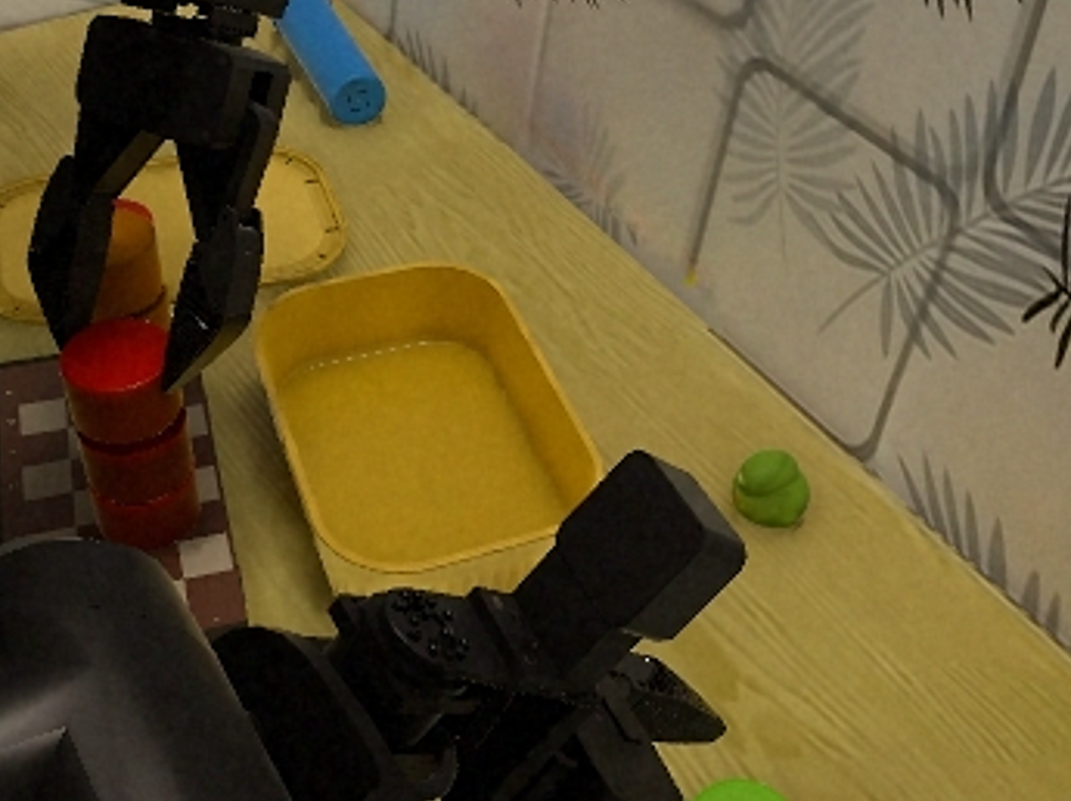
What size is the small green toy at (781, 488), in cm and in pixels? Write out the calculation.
Real size ≈ 4.7 cm
Edge pixels: (730, 488), (810, 488)
Size in the image = 810 - 730 = 80 px
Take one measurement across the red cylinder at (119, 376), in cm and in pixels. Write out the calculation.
Real size ≈ 6.3 cm
Edge pixels: (105, 320), (135, 440)
Size in the image = sqrt((135 - 105)^2 + (440 - 320)^2) = 124 px
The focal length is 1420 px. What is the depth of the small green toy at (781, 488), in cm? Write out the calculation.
Distance from the camera = focal length * real size / size in the image = 1420 * 4.7 / 80 = 83.4 cm
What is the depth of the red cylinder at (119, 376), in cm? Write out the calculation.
Distance from the camera = focal length * real size / size in the image = 1420 * 6.3 / 124 = 72.1 cm
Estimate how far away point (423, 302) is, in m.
0.93
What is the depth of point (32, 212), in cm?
101.5
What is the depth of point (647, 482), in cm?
46.2
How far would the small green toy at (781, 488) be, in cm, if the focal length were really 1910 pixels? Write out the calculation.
Distance from the camera = focal length * real size / size in the image = 1910 * 4.7 / 80 = 112.2 cm
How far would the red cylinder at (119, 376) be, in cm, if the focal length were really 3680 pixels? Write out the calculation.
Distance from the camera = focal length * real size / size in the image = 3680 * 6.3 / 124 = 187.0 cm
